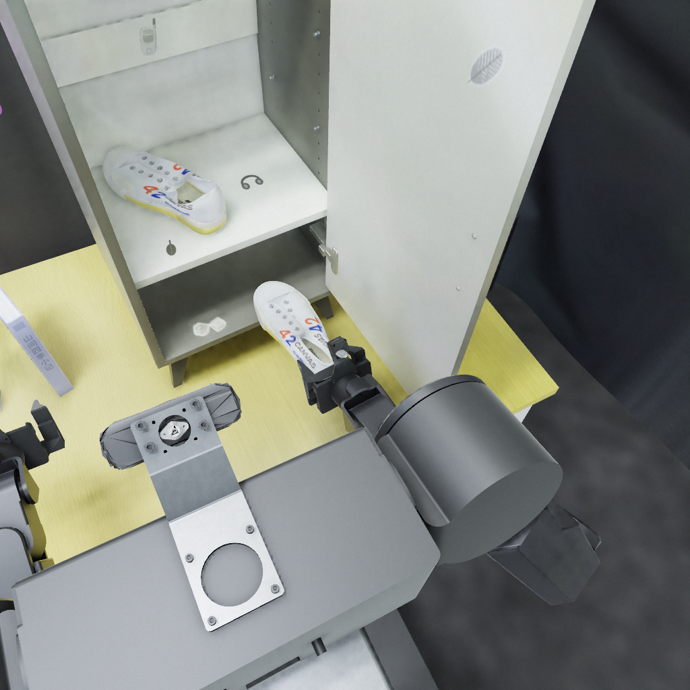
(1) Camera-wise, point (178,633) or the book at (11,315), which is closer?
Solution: point (178,633)
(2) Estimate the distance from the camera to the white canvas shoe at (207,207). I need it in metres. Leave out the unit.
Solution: 0.97
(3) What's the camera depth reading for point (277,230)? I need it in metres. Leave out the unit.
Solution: 1.04
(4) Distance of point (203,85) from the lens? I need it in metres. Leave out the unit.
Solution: 1.09
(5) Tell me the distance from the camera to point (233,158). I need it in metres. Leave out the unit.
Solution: 1.12
